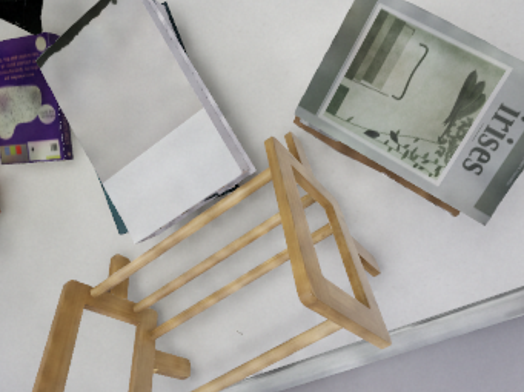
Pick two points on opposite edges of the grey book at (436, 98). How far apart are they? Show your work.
Physical span ≈ 14.7 cm
Edge pixels: (396, 175), (472, 33)
Apparent span = √((472 − 396)² + (175 − 33)²) = 161 px
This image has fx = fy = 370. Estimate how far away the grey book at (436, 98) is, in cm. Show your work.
Distance from the camera = focal length × physical span / apparent span = 370 × 14.7 / 161 = 33.8 cm
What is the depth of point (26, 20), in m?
0.51
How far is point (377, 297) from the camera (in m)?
0.51
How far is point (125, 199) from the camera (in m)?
0.46
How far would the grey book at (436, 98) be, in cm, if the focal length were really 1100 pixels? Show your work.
Distance from the camera = focal length × physical span / apparent span = 1100 × 14.7 / 161 = 100.4 cm
